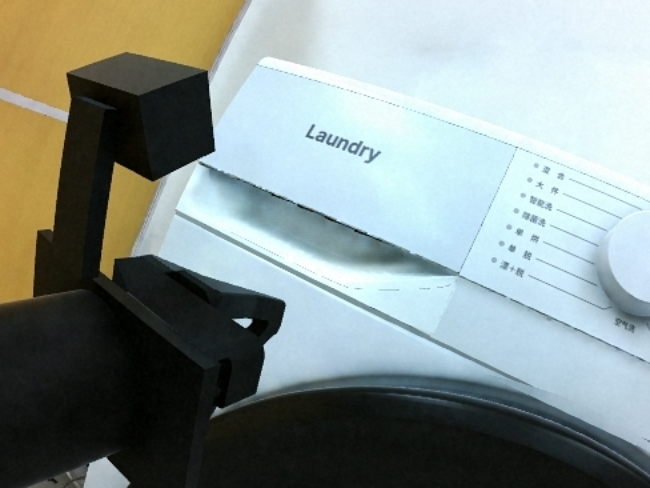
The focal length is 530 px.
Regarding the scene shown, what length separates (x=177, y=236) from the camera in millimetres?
361

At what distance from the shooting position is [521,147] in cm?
29.6

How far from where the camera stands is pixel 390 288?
0.979 feet

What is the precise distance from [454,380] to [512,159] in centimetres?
13.3

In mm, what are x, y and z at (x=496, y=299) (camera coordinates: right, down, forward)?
(93, 30, 276)

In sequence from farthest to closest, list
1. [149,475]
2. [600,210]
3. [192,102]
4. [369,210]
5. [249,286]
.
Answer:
[249,286] → [369,210] → [600,210] → [149,475] → [192,102]

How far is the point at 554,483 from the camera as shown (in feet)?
0.721

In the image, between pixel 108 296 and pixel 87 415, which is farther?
pixel 108 296

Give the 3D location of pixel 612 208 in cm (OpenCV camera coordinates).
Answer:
(16.2, -2.1, 26.7)

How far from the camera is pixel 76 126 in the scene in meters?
0.133

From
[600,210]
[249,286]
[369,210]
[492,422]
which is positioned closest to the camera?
[492,422]

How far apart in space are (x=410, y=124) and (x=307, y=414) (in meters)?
0.184

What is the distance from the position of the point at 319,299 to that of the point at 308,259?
3.5 centimetres

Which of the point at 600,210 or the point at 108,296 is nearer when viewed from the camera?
the point at 108,296

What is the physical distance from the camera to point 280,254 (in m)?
0.330

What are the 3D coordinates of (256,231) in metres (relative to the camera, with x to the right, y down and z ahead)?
(-0.048, -0.009, 0.364)

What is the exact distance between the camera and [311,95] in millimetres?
352

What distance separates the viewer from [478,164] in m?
0.300

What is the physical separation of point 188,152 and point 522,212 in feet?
0.677

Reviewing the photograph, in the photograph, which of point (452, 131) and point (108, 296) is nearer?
point (108, 296)

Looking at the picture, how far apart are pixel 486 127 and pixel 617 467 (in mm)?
208

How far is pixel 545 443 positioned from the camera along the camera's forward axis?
22.5 cm

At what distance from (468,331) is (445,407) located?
4.9 centimetres
